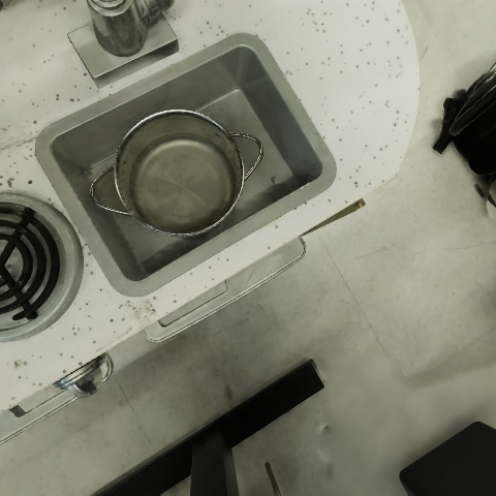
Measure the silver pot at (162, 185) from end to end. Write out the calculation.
Actual size ≈ 13.1 cm
Edge pixels: (119, 145), (238, 199)
Apparent size = sqrt((238 - 119)^2 + (199 - 145)^2) = 131 px
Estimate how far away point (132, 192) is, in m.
0.412
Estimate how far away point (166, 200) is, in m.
0.421
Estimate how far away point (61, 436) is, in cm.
84.4
